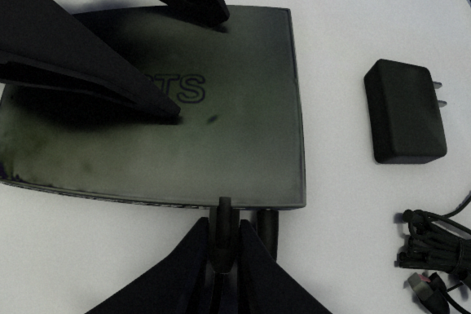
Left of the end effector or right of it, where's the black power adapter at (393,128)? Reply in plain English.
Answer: To bring the tool in line with the black power adapter at (393,128), nudge it right.
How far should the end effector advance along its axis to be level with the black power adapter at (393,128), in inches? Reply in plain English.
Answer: The axial distance from the jaws to the black power adapter at (393,128) is 1.0 inches.
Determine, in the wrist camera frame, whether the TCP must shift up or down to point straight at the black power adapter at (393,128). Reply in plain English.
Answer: In image space, the end effector points at the black power adapter at (393,128) after moving up.
